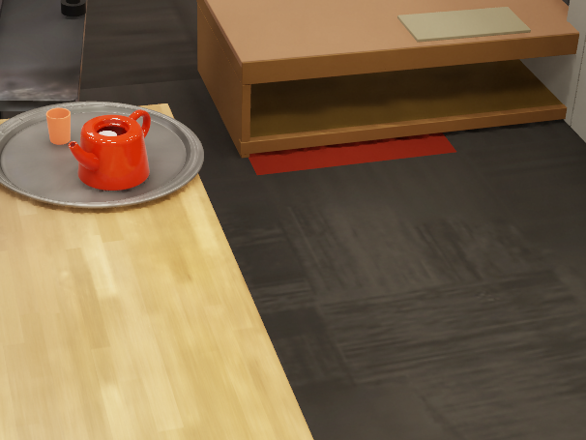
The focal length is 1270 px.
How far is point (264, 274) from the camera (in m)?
3.081
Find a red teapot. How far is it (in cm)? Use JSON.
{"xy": [116, 156], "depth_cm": 194.0}
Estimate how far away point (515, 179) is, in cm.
354.4
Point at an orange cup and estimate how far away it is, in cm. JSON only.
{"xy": [55, 130], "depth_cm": 205.7}
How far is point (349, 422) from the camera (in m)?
2.660
